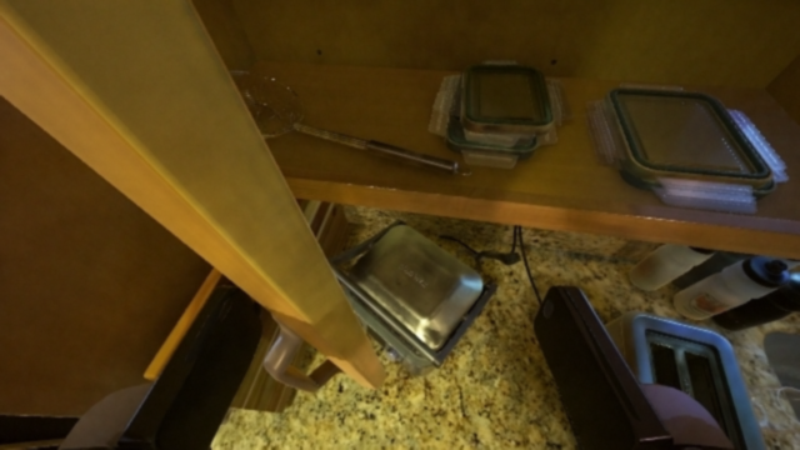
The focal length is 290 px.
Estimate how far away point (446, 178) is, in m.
0.366
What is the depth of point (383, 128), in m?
0.430
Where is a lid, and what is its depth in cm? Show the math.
Location: (526, 96)
Edge pixels: (443, 98), (569, 105)
Size in the image = sqrt((569 - 443)^2 + (105 - 98)^2) = 126 px
Physical size ≈ 16.3 cm
Depth = focal length * physical size / size in the image = 290 * 16.3 / 126 = 37.5 cm
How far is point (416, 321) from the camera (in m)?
0.626
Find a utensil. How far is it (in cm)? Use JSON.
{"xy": [376, 148], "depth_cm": 37.7}
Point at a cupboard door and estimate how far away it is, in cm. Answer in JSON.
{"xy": [200, 141], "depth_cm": 3.9}
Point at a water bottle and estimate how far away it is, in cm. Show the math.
Location: (701, 300)
Edge pixels: (678, 311), (751, 278)
Size in the image = sqrt((751 - 678)^2 + (311 - 278)^2) = 80 px
Physical size ≈ 18.6 cm
Depth = focal length * physical size / size in the image = 290 * 18.6 / 80 = 67.4 cm
